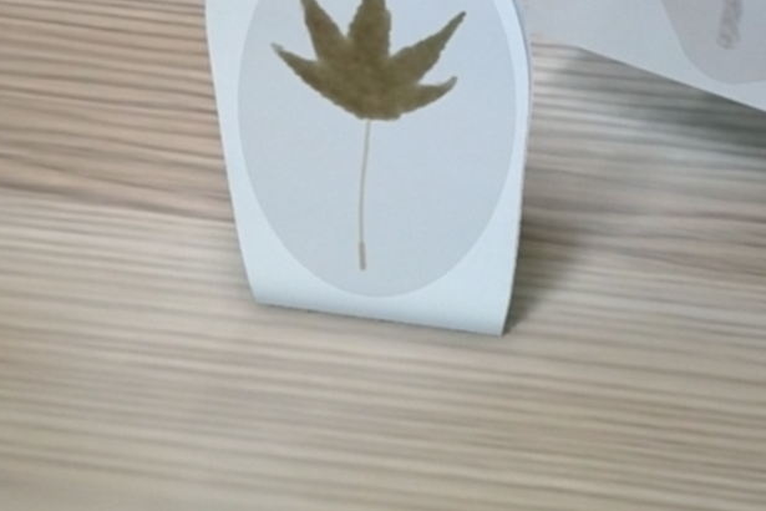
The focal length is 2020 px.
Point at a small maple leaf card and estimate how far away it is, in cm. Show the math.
Pixel: (406, 214)
Endpoints: (211, 72), (531, 105)
Size in the image = √((531 - 211)² + (105 - 72)²) = 322 px
True size ≈ 5.7 cm
Depth = focal length × true size / size in the image = 2020 × 5.7 / 322 = 35.8 cm
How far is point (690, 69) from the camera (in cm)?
41.3
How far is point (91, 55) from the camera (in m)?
0.459
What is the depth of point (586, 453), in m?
0.353
